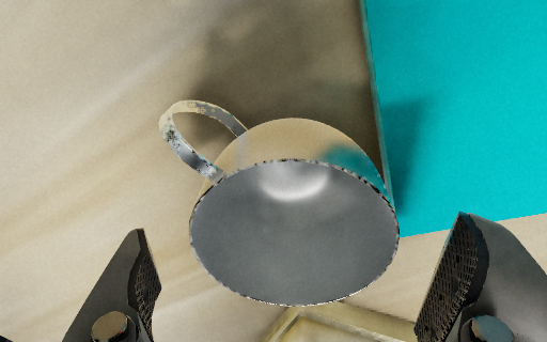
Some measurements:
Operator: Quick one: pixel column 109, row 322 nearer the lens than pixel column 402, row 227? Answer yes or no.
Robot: Yes.
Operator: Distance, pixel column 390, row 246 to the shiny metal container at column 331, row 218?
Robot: About 4.8 centimeters.
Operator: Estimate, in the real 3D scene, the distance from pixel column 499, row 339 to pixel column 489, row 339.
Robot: About 0.2 centimeters.
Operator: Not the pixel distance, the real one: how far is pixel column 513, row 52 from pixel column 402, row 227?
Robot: About 8.8 centimeters.
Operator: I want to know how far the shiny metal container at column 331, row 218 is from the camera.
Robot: About 17.1 centimeters.
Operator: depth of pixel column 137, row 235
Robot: About 11.3 centimeters.
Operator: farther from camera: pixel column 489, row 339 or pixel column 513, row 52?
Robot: Pixel column 513, row 52.
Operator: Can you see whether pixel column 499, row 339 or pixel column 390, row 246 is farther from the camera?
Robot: Pixel column 390, row 246.
